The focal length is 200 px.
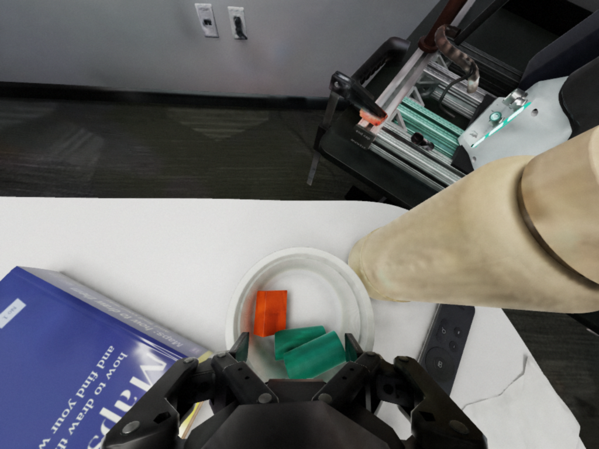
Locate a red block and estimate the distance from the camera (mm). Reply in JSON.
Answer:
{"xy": [270, 325], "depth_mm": 225}

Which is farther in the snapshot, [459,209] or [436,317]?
[436,317]

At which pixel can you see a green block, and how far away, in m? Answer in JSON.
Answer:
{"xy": [308, 361], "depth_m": 0.192}

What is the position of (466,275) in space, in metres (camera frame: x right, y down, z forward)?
(0.098, 0.030, 0.115)

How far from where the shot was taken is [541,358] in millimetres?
1024

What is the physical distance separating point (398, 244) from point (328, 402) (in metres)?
0.127

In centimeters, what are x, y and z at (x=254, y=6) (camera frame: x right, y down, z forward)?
(-20.1, -98.3, 88.6)

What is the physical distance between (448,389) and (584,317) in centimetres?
25.7

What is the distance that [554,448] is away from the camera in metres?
0.241

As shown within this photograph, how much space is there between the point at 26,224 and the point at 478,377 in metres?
0.635

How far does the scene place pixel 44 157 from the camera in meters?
1.098

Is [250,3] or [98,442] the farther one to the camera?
[250,3]

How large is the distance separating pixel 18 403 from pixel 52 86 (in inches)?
71.73

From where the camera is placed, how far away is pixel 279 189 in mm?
1182

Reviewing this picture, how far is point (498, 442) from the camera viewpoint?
0.238m

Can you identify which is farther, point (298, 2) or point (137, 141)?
point (137, 141)

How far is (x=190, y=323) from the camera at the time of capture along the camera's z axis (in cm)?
24.6

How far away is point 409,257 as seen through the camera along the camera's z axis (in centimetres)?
15.5

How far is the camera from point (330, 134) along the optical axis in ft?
1.164
